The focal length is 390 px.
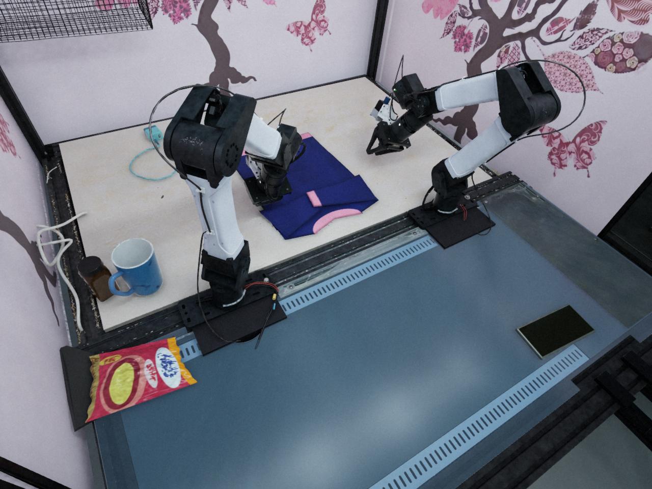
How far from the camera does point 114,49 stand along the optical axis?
3.680 feet

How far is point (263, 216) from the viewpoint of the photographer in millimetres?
1022

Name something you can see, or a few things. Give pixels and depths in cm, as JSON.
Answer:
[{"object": "black wire basket", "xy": [147, 14], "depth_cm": 96.3}, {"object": "thin black rectangular panel", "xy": [560, 332], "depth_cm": 82.8}]

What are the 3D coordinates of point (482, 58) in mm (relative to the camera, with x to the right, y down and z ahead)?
(463, -551, 1161)

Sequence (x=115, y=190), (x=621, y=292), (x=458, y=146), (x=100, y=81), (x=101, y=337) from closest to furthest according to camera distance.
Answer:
(x=101, y=337)
(x=621, y=292)
(x=115, y=190)
(x=100, y=81)
(x=458, y=146)

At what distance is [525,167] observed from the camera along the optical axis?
1.162 metres

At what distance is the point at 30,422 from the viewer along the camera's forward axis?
535mm

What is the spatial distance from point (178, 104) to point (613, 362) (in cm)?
140.3

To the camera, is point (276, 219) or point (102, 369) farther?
point (276, 219)

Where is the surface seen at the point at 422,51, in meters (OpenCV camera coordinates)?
(0.334, -0.667, 1.358)

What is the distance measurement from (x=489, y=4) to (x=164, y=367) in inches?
47.88

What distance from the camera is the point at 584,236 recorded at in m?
1.035

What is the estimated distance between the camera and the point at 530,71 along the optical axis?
762 mm

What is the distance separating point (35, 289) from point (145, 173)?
45.4 cm

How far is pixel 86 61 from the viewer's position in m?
1.106

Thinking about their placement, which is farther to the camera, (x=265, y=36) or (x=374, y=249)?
(x=265, y=36)

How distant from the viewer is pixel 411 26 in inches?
53.71

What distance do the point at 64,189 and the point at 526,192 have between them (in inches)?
50.92
